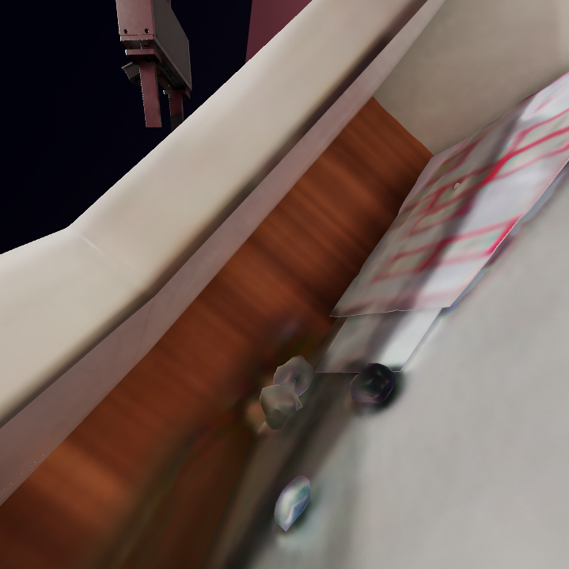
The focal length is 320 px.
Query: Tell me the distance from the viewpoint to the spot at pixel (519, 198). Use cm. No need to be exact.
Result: ~18cm
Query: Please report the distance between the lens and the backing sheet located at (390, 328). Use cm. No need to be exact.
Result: ~20cm
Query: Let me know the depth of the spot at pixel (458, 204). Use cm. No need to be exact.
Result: ~23cm
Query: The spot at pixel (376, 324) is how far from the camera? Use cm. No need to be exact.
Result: ~22cm
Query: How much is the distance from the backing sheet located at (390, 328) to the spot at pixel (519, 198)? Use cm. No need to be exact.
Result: ~10cm
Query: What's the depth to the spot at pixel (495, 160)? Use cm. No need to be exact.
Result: ~23cm
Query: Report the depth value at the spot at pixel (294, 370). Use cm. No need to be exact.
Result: ~24cm
